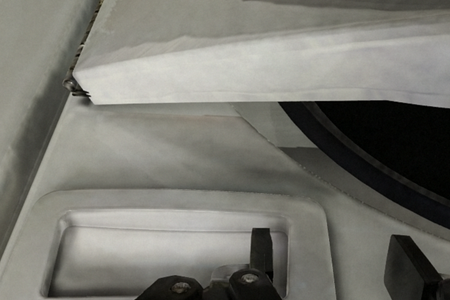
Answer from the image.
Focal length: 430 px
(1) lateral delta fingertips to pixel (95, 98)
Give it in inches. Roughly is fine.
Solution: 5 inches left
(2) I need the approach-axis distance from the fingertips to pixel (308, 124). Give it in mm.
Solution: 140 millimetres
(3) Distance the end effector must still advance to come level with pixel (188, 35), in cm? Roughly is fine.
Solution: 6 centimetres
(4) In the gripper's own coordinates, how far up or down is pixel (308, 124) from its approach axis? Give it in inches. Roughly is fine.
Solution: 1 inch up
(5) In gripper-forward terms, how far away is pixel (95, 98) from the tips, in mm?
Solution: 101 millimetres
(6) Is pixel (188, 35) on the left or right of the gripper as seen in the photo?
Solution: Left
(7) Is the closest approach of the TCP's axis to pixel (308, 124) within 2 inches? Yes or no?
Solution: Yes
